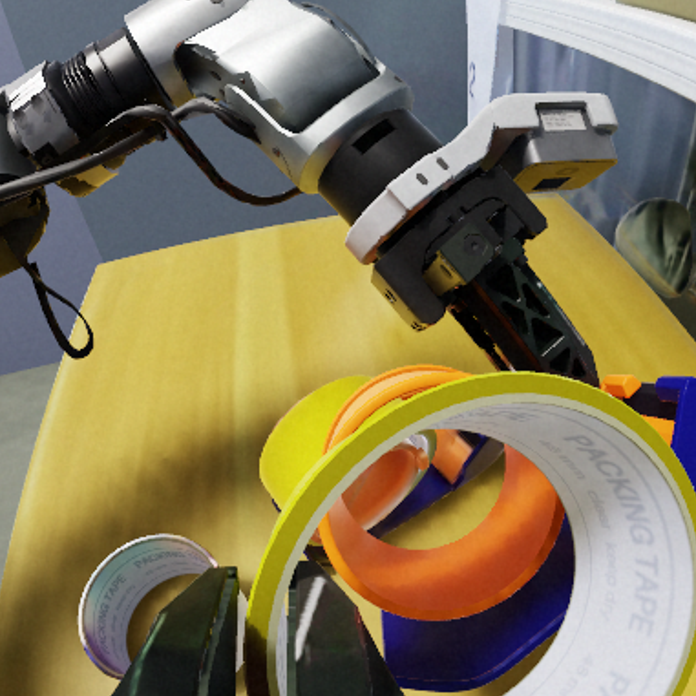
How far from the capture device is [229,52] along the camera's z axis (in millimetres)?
168

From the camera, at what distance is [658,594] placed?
8.1 centimetres

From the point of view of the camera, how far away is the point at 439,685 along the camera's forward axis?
0.13 metres

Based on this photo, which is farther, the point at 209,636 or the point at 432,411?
the point at 432,411

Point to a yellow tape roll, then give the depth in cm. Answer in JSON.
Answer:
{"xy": [609, 455], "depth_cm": 8.7}

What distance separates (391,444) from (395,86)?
0.481 ft

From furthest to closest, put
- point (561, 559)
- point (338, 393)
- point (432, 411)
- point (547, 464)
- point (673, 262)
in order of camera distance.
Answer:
point (673, 262)
point (338, 393)
point (561, 559)
point (547, 464)
point (432, 411)

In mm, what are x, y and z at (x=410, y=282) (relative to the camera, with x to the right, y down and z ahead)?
(21, -22, 170)

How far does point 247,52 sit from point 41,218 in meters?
0.11

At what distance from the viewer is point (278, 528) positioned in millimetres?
67

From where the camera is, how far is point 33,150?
170mm

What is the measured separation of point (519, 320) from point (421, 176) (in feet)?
0.20

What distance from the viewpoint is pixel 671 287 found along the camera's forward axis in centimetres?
51.5

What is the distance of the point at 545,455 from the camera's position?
0.363ft

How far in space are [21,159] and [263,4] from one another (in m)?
0.12

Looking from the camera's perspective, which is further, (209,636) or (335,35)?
(335,35)

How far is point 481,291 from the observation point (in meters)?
0.17

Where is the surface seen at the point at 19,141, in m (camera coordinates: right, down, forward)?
(-0.137, -0.093, 0.173)
